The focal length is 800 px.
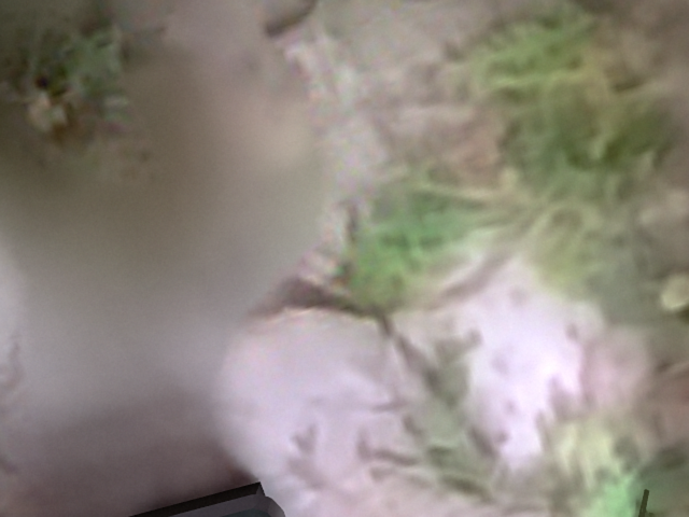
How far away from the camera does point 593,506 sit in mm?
297

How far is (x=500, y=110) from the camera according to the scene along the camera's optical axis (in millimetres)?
271

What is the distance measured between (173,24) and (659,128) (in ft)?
0.55

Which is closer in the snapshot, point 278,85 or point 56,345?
point 278,85

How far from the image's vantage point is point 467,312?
286 mm

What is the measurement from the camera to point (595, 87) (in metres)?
0.27

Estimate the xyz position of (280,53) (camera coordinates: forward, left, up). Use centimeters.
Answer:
(27.2, 2.2, 7.0)

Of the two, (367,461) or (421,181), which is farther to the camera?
(367,461)

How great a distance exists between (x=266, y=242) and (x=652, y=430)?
0.512 ft

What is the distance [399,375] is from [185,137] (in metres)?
0.12

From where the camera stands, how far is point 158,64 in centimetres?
27.6

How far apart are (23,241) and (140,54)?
0.267 feet

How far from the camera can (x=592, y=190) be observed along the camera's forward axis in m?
0.27

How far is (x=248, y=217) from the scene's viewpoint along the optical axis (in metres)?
0.28

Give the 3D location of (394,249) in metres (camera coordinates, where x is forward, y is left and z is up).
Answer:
(0.283, -0.018, 0.003)

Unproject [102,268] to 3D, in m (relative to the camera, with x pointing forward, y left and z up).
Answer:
(0.291, 0.089, -0.004)

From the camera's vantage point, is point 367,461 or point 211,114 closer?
point 211,114

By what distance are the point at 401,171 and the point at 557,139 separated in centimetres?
5.4

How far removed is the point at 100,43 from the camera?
10.85 inches

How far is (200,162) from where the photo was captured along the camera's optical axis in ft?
0.92

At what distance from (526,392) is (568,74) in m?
0.11
